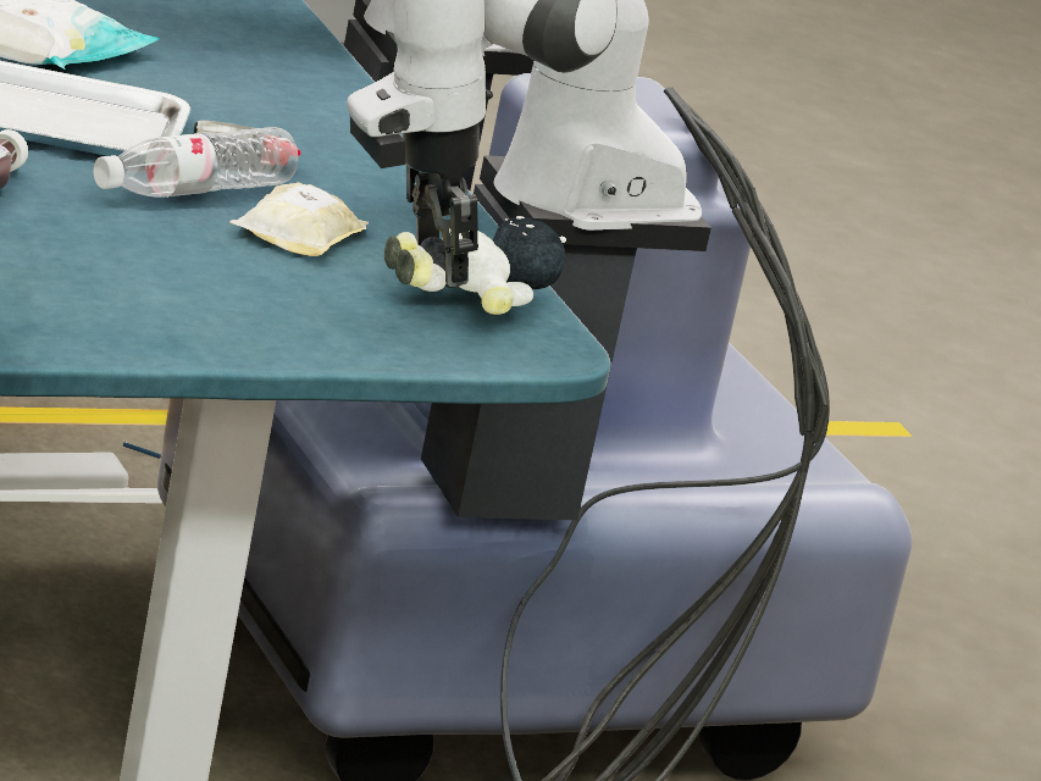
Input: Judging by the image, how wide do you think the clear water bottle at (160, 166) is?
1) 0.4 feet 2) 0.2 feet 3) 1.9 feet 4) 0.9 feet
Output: 2) 0.2 feet
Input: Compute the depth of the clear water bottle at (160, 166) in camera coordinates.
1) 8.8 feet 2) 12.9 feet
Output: 2) 12.9 feet
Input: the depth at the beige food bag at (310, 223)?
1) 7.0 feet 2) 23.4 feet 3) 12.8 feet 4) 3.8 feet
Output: 3) 12.8 feet
